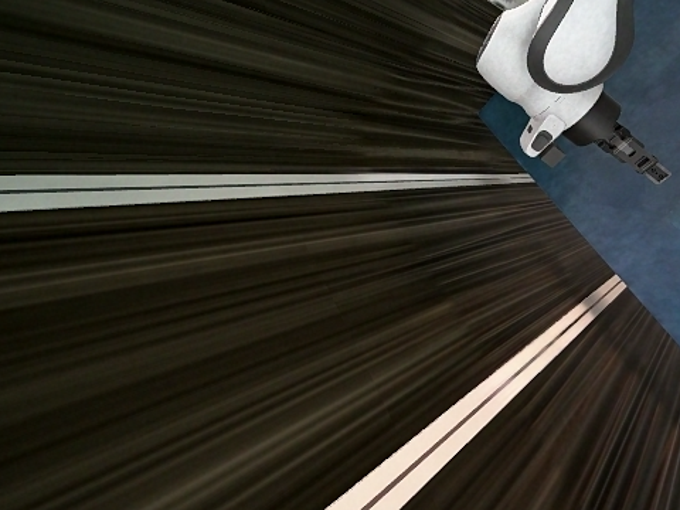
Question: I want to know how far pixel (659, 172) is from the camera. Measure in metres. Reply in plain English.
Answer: Somewhere near 0.450 m.

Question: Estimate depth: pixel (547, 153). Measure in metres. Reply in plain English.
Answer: Approximately 0.488 m.

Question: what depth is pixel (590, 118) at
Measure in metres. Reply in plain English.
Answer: 0.452 m, roughly.

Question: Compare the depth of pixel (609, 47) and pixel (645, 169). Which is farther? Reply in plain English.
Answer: I'd go with pixel (645, 169).

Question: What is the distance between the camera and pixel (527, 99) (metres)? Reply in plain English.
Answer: The camera is 0.469 m from pixel (527, 99).

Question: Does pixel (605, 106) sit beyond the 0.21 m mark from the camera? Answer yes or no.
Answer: yes

